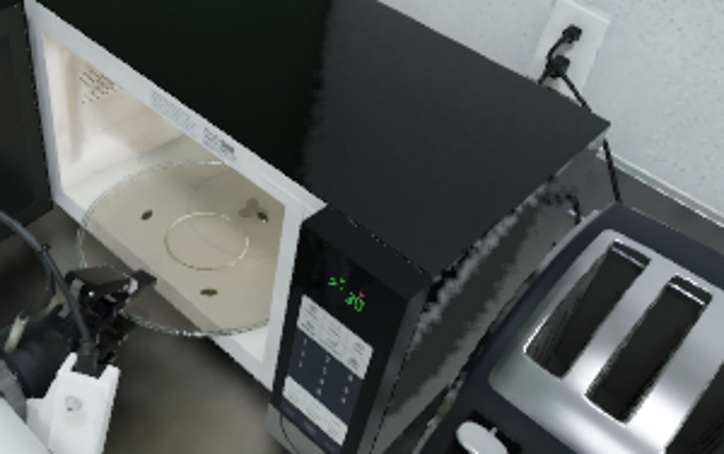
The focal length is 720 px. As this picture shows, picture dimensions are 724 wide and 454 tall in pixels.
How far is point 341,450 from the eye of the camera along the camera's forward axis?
0.588 metres

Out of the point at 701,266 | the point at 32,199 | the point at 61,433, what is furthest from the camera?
the point at 32,199

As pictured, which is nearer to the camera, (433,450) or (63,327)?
(63,327)

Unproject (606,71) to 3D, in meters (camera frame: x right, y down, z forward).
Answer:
(0.306, -0.195, 0.915)

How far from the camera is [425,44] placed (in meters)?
0.706

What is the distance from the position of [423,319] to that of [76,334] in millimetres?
299

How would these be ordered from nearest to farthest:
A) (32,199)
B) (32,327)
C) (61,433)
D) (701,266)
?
(61,433)
(32,327)
(701,266)
(32,199)

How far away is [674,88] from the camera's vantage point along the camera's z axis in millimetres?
871

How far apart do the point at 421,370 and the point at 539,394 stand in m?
0.094

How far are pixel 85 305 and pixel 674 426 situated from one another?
1.518 ft

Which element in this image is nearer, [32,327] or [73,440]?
[73,440]

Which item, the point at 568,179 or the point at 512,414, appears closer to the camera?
the point at 512,414

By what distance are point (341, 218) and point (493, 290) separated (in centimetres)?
21.1

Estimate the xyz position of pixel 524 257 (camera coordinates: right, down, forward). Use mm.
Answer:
(151, 28, 682)

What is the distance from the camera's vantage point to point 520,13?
0.955 meters

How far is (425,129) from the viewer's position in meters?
0.598

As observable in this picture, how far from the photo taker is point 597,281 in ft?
2.174

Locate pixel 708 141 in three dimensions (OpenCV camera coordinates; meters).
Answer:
(0.410, -0.102, 0.874)

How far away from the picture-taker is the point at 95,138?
0.802m

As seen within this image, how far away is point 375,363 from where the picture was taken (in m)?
0.507

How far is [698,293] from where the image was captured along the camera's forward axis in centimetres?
60.2

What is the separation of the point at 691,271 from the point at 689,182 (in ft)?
1.103

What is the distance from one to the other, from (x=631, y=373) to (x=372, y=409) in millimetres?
281
